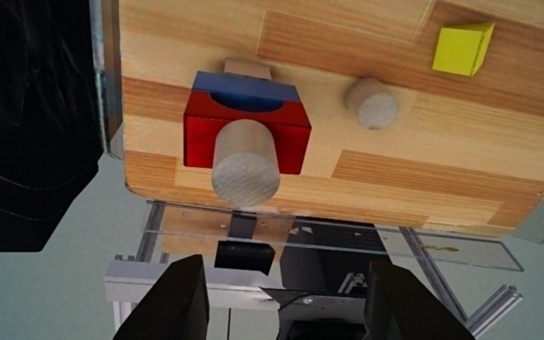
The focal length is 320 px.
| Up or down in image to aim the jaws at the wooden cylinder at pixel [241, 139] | up |
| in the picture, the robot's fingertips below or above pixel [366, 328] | above |
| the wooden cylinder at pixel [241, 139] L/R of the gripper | left |
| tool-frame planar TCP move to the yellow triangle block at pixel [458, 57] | 12 cm to the right, 6 cm up |
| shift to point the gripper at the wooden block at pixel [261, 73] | 1 cm to the left, 5 cm up |
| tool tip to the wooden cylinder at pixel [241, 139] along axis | 4 cm |
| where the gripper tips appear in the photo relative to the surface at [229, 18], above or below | below |
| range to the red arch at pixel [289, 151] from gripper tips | 7 cm |
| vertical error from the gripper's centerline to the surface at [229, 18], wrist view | 9 cm up |
